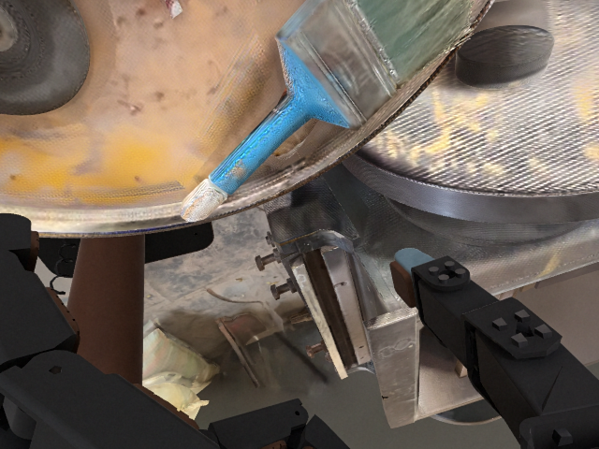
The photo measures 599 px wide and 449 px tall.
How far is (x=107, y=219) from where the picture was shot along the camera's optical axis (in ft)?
0.977

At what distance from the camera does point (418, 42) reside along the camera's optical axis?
0.831 feet

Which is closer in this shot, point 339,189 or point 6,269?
point 6,269

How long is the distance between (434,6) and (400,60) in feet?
0.130

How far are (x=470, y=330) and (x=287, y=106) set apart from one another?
0.201 m

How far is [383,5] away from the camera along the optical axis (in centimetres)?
22.6

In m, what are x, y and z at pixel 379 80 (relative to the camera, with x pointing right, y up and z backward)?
(0.062, 0.111, -0.261)

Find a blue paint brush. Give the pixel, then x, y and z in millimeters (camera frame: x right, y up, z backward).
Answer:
(333, 71), at (25, 110, -242)

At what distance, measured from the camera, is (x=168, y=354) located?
182.2 centimetres

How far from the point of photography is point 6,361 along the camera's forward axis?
2.85 inches

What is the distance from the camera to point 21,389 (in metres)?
0.068

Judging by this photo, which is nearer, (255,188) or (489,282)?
(255,188)

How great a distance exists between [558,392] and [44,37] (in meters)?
0.290

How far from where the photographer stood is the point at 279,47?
0.780ft

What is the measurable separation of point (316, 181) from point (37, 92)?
0.429m

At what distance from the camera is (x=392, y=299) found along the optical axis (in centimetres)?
43.9

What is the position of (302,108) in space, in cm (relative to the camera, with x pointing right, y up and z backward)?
(0.3, 8.9, -25.8)

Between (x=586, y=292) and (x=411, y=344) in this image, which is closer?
(x=411, y=344)
